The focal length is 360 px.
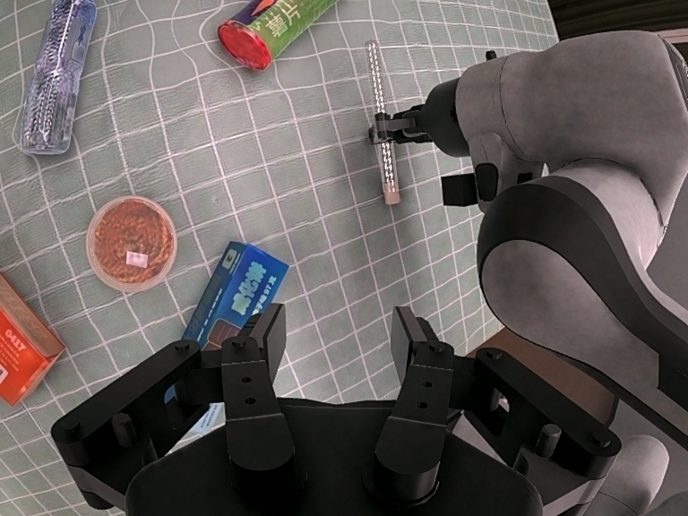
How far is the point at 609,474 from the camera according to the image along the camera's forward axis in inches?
14.01

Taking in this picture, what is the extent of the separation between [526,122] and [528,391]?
194mm

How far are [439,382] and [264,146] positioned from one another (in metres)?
0.34

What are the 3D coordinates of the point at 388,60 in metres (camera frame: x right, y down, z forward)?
(0.058, -0.260, 0.417)

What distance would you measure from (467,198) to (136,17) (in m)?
0.38

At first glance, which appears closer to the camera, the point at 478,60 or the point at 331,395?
the point at 331,395

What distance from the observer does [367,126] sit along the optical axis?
0.42m

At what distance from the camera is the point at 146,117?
301 millimetres

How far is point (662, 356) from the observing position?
115mm

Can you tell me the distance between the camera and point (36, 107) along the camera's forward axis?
20.6cm

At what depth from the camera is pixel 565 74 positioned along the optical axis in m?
0.17

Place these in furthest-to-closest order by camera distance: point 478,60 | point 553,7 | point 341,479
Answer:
1. point 553,7
2. point 478,60
3. point 341,479

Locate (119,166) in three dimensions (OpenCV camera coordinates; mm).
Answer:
(-222, -91, 296)

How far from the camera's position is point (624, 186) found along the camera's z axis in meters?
0.16

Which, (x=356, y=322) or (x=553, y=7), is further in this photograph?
(x=553, y=7)

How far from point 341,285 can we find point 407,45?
1.114 feet

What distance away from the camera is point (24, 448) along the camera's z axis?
265mm
